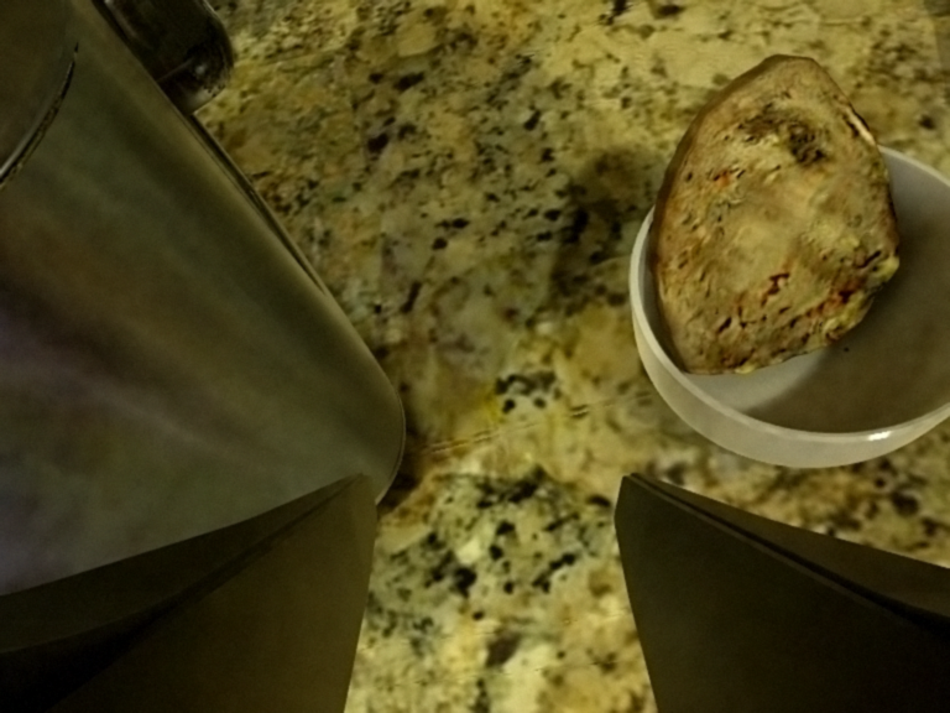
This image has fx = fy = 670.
Prompt: how far forward must the claw go to be level with point column 593, row 161
Response: 22.8 cm

Prompt: Going 10 cm along the direction the fingers point: short of point column 359, row 199 still? (Y/N)
Response: Y

Prompt: Where's point column 578, row 560 relative to the claw, left or right?
Response: right

Prompt: Along the gripper's pointing direction, how far is the fingertip plane from point column 578, row 560?
Response: 6.7 cm

Prompt: Please report the left/right offset of point column 593, row 161 from the gripper.
Response: right 5.2 cm

Prompt: What's the lateral misalignment of point column 359, row 199 relative to the jaws?
Response: left 6.1 cm

